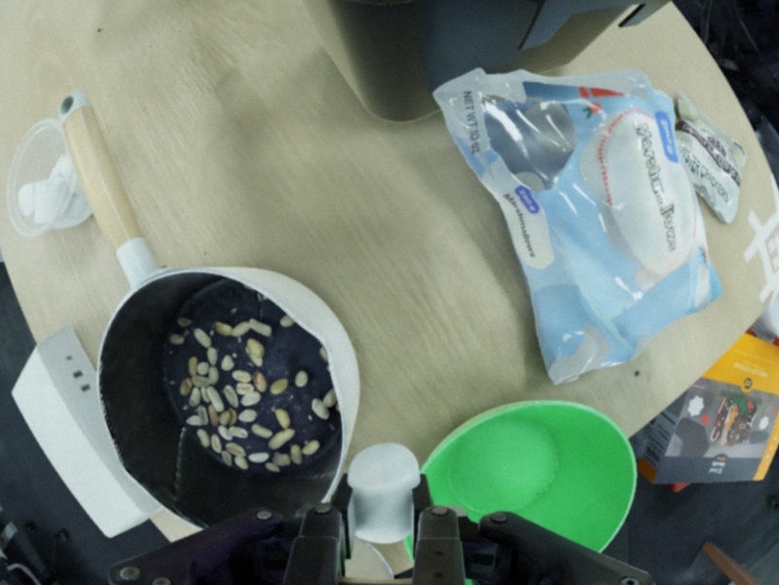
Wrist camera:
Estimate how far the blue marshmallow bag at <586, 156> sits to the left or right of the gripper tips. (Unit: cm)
10.5 to the right
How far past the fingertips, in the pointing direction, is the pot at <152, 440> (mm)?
69
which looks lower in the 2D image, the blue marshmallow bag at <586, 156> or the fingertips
The fingertips.
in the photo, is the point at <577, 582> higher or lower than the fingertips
Lower.
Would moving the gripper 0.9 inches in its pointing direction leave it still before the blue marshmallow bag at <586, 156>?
No.
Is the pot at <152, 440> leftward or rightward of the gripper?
left
